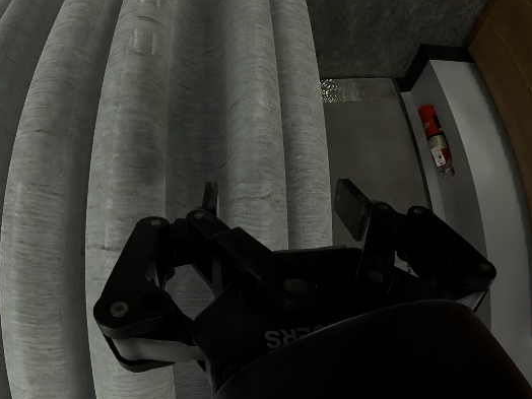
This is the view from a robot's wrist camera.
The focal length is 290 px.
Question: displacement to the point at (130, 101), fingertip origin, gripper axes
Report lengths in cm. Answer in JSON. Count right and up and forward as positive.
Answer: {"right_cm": -9.5, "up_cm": 5.3, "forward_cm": 3.1}

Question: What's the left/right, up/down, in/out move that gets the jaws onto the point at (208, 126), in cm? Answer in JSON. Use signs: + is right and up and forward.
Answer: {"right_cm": -4.7, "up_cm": 0.7, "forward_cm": 14.9}

